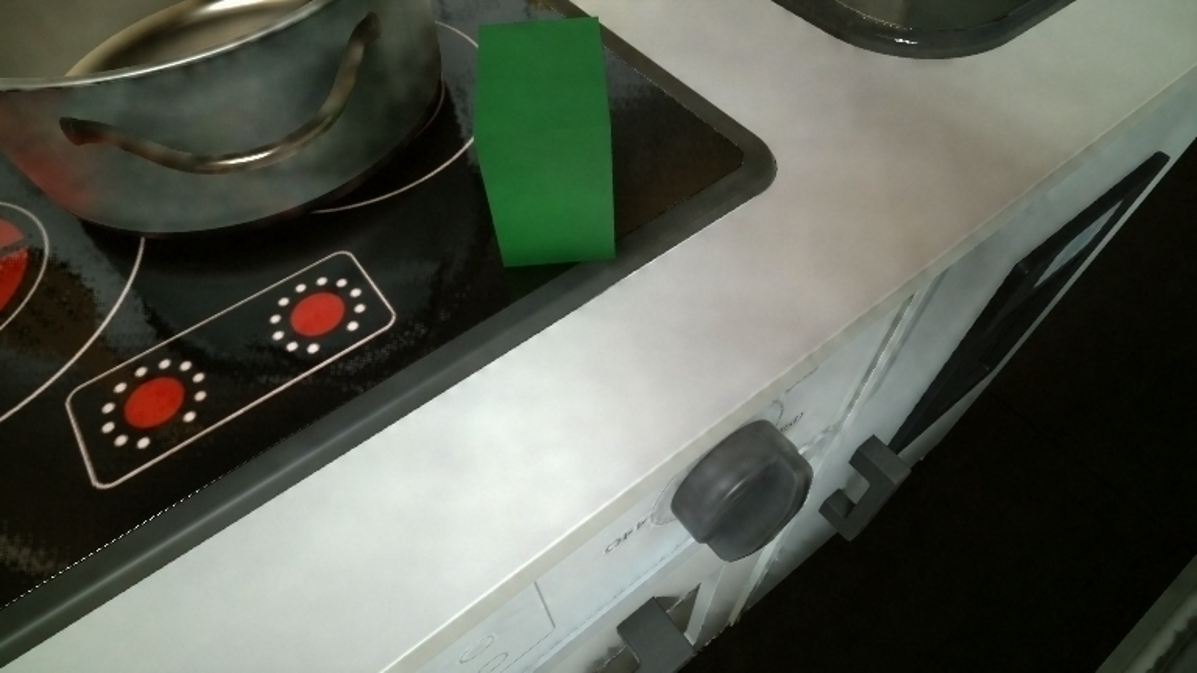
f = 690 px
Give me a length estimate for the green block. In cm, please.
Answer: Approximately 5.3cm
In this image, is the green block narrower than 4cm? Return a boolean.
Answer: True
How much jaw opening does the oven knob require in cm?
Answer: Approximately 3.9cm
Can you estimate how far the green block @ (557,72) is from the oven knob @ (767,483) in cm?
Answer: Approximately 12.0cm
